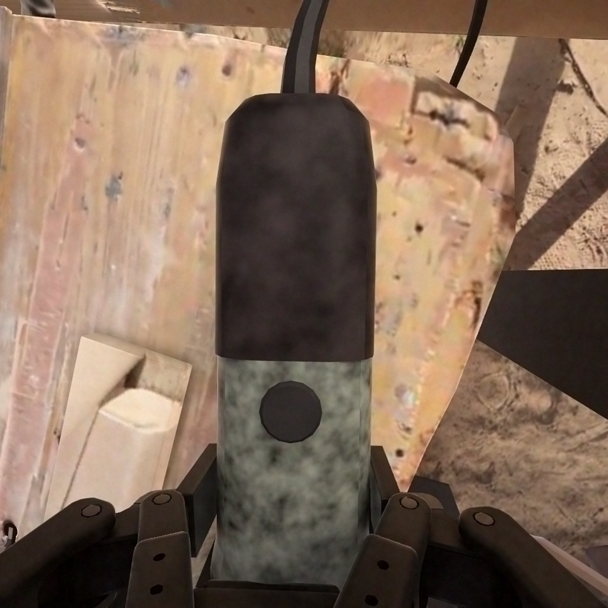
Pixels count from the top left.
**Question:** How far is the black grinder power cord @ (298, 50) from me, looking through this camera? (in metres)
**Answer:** 0.134 metres

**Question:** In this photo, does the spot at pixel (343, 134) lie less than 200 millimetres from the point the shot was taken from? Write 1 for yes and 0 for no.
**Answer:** 1

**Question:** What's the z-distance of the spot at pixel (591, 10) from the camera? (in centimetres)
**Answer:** 58.7 centimetres

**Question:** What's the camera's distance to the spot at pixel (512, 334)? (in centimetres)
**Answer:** 52.8 centimetres

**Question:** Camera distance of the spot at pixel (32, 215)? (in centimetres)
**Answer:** 24.3 centimetres

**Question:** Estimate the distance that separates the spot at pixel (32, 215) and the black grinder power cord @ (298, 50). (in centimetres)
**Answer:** 21.4 centimetres

